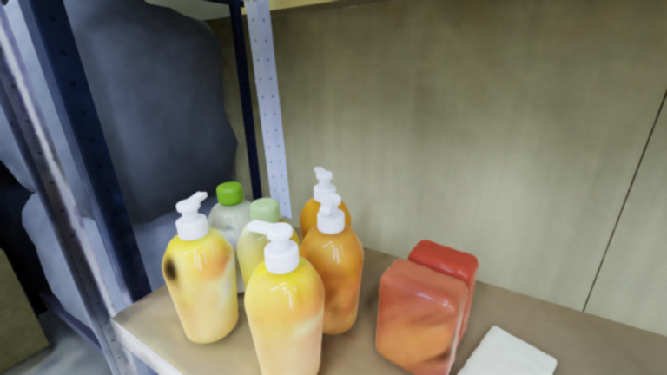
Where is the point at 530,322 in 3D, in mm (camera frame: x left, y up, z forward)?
(-292, -201, 436)

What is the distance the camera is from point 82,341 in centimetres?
97.3

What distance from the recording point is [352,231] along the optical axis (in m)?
0.394

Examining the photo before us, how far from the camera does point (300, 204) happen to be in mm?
731

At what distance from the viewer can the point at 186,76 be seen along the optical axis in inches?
21.22

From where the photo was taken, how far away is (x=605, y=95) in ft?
1.277

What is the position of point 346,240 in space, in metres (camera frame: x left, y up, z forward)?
(-0.016, -0.068, 0.374)

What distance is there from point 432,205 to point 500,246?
13.6cm

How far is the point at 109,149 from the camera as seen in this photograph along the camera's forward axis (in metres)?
0.473

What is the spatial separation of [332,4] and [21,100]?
464mm

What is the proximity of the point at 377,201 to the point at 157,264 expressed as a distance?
0.457 metres

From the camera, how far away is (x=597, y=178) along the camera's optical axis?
0.421 meters

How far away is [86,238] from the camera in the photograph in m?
0.405

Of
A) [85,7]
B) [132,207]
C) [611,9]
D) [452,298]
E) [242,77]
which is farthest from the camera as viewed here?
[242,77]

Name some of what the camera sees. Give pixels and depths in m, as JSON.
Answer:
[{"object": "orange container", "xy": [421, 345], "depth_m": 0.333}, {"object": "yellow pump bottle", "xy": [205, 249], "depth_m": 0.362}]

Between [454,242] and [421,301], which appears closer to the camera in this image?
[421,301]

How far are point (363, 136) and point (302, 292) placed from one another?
36.7 centimetres

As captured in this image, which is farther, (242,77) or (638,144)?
(242,77)
